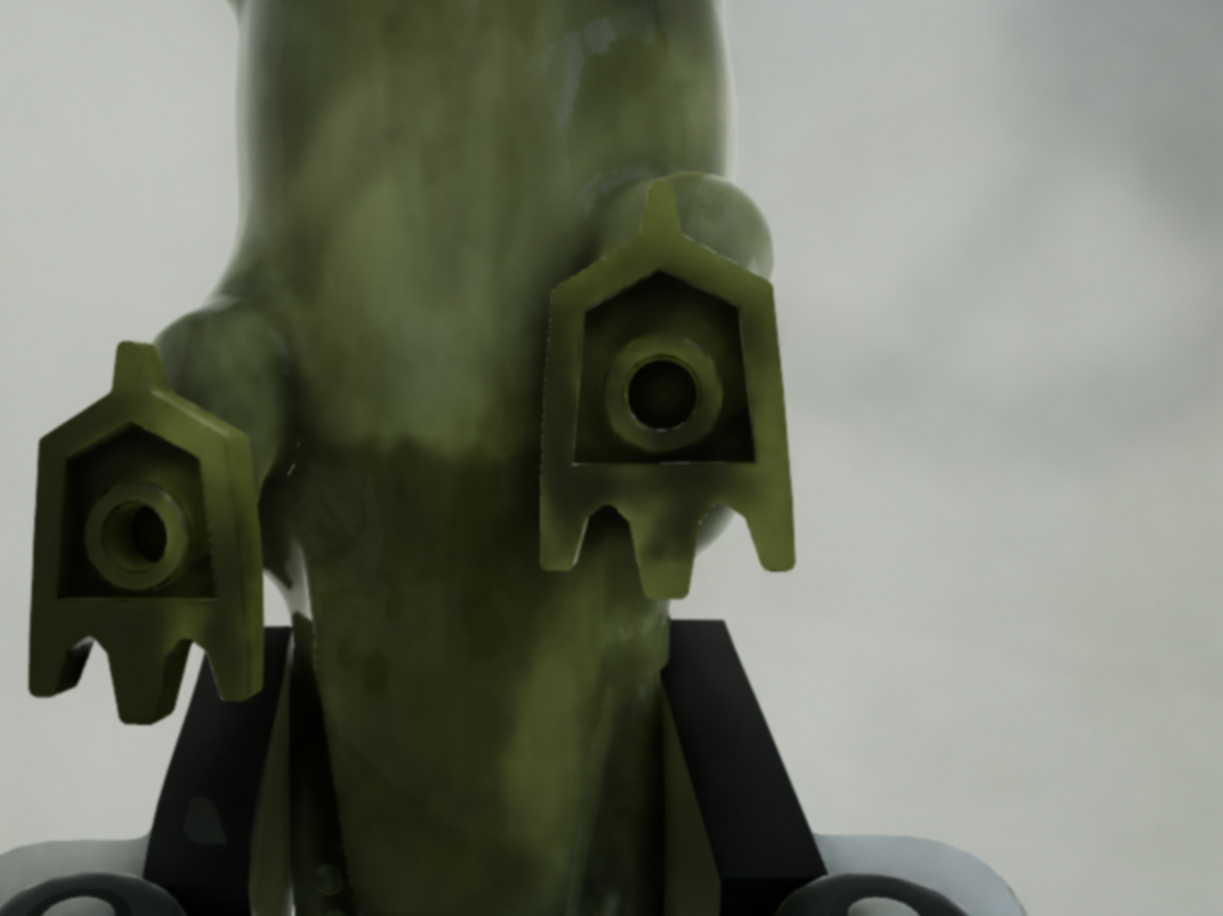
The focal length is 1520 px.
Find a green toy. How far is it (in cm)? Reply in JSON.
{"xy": [513, 462], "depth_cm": 10.6}
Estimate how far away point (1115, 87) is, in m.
0.22
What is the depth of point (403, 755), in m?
0.11
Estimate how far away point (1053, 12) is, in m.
0.22
